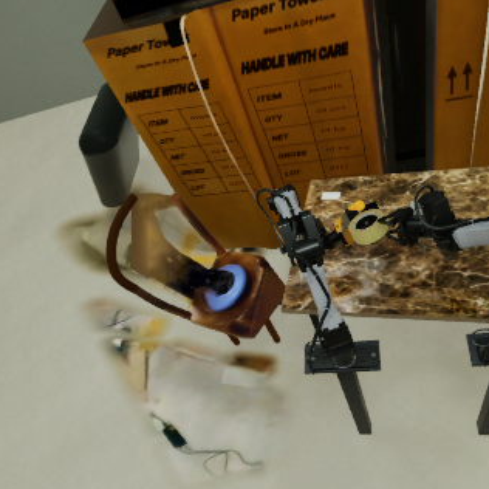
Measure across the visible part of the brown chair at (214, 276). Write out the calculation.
Physical size ≈ 80.1 cm
Opposite edges: (113, 219), (273, 310)
Apparent size = √((273 - 113)² + (310 - 219)²) = 184 px
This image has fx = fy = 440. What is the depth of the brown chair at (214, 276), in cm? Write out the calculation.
Distance from the camera = focal length · physical size / apparent size = 440 · 80.1 / 184 = 191.5 cm
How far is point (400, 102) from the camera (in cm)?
233.3
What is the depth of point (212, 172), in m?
2.14
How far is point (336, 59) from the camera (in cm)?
155.9
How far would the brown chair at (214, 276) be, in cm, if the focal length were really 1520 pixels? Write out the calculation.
Distance from the camera = focal length · physical size / apparent size = 1520 · 80.1 / 184 = 661.7 cm
